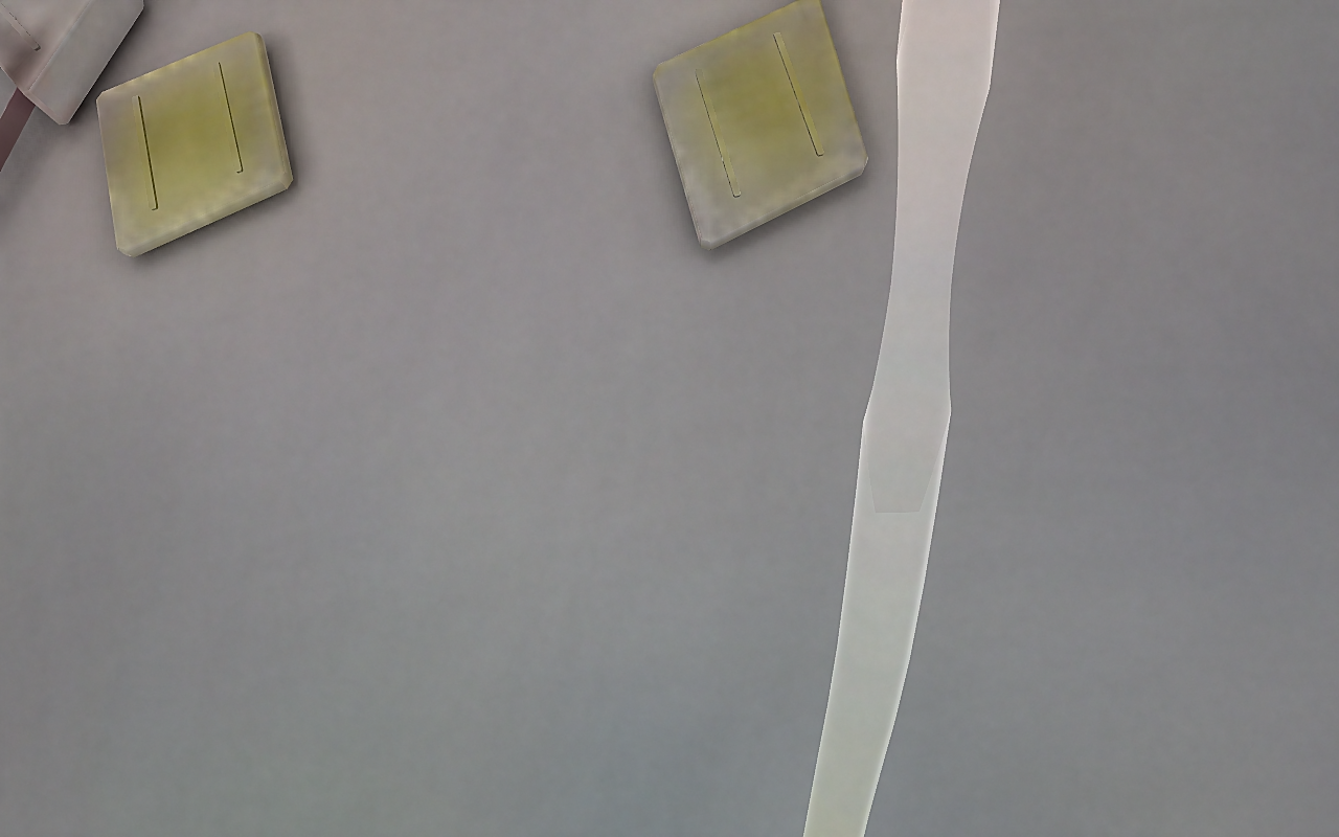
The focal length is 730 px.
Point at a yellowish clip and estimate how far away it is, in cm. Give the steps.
Position in the image: (741, 146)
Opposite edges: (672, 149), (849, 96)
Size in pixels = √((849 - 672)² + (149 - 96)²) = 185 px
True size ≈ 2.4 cm
Distance from the camera = focal length · true size / size in pixels = 730 · 2.4 / 185 = 9.5 cm
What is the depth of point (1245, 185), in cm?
9.0
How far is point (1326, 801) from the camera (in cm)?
6.8
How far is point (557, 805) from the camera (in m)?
0.07
